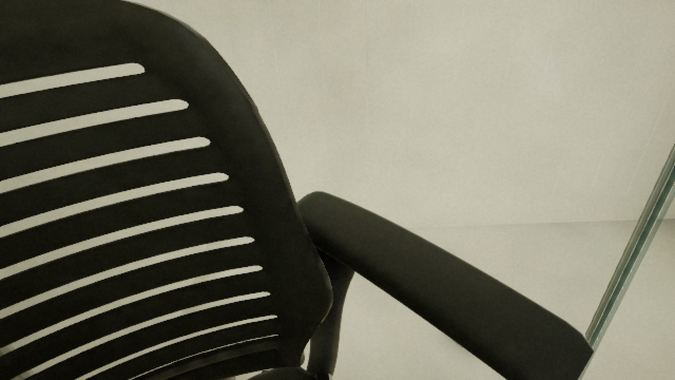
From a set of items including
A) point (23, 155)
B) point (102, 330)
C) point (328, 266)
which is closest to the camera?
point (23, 155)

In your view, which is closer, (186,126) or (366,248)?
(186,126)

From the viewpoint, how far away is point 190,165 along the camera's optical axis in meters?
0.284

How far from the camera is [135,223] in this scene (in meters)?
0.289

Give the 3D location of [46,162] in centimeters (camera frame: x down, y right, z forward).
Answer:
(-1.7, -17.6, 26.0)

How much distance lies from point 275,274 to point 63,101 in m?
0.179

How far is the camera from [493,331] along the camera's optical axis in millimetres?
248

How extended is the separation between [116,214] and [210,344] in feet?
0.438

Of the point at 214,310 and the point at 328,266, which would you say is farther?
the point at 328,266

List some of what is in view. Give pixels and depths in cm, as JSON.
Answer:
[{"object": "black office chair", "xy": [321, 272], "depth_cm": 33.2}]

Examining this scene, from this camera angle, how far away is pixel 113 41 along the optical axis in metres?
0.252

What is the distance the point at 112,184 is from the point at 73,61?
0.076 m

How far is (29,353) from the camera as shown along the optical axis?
0.943 feet

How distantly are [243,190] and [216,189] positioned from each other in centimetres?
1.8

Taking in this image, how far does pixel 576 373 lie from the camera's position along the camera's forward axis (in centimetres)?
23.1

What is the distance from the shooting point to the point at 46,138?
257 millimetres

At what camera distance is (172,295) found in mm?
316

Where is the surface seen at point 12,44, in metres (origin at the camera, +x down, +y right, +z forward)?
(-0.080, -0.180, 0.238)
